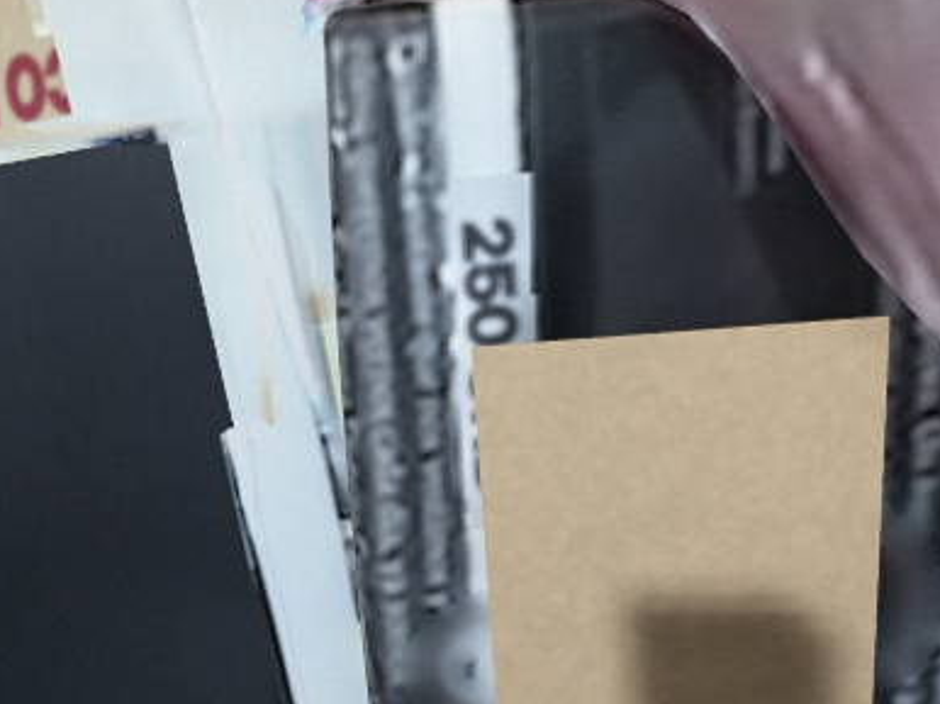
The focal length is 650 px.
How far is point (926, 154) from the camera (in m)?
0.081
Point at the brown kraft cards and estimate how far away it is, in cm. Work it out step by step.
Pixel: (726, 522)
Edge pixels: (489, 628), (876, 600)
Size in pixels = sqrt((876 - 489)^2 + (628 - 600)^2) = 388 px
Actual size ≈ 6.3 cm
Distance = focal length * actual size / size in pixels = 650 * 6.3 / 388 = 10.6 cm
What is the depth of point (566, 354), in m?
0.102
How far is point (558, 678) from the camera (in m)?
0.112
